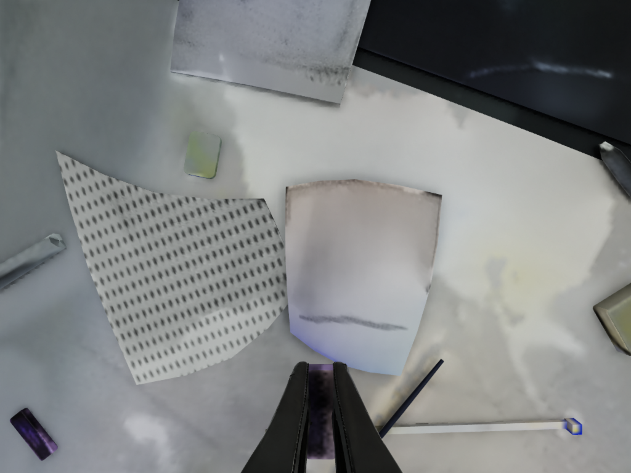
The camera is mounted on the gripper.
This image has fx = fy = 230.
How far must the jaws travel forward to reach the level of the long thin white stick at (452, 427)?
It's 3.3 centimetres.
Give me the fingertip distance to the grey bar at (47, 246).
The grey bar at (47, 246) is 20.3 centimetres away.
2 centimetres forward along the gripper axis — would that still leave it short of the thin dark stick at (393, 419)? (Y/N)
Y
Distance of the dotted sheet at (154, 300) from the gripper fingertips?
approx 13.6 centimetres
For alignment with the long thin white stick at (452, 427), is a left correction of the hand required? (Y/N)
N
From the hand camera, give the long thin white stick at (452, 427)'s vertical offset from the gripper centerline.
I'd say 9.5 centimetres down.
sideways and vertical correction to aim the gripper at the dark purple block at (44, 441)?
19.9 centimetres left and 11.5 centimetres down should do it.
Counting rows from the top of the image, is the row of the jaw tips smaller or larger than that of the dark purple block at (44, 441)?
The row number is smaller for the jaw tips.
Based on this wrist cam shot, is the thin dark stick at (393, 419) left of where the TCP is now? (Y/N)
N
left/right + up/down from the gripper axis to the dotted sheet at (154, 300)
Aligning the claw with the dotted sheet at (154, 300) in the gripper frame takes 11.7 centimetres left and 1.7 centimetres down.
